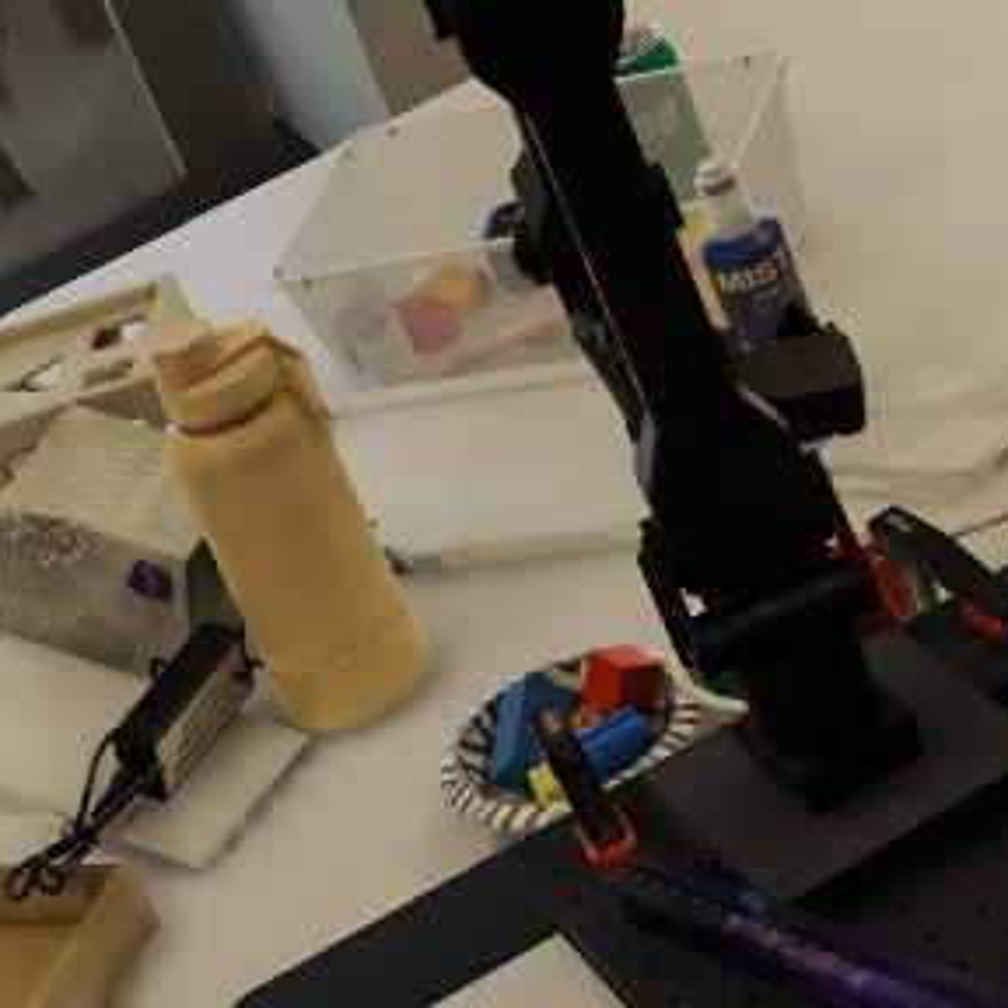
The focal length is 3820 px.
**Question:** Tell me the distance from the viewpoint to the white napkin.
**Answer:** 7 ft

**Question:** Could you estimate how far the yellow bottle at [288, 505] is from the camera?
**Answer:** 7 ft

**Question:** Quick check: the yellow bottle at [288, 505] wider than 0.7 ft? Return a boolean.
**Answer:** false

